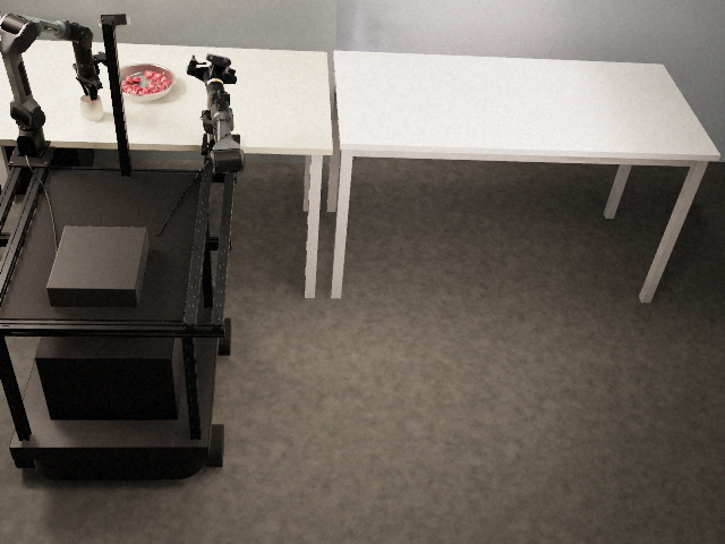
between the spot at (431, 299) and the small steel cup at pixel (86, 109) which is further from camera
Tell me briefly. The spot at (431, 299) is the farther one.
How much more distant than the spot at (154, 474) is the spot at (337, 377) (metres)? Tell me briefly. Roughly 0.46 m farther from the camera.
At what distance from the camera does the steel bowl at pixel (136, 70) appear (metres)? Tell me briefly. Somewhere near 3.20 m.
Please tell me the depth of the spot at (370, 532) as seen from the camera. (in metres) Tell me briefly. Somewhere near 2.72 m.
How far away from the viewer does the spot at (448, 316) sit (metres)? Tell me briefly. Looks like 3.46 m.
What distance is the spot at (454, 506) from the camera at (metres)? Tell me briefly. It's about 2.81 m away.
Give me the range from the camera to the spot at (155, 393). (in metres) Tell me briefly. It's about 2.59 m away.
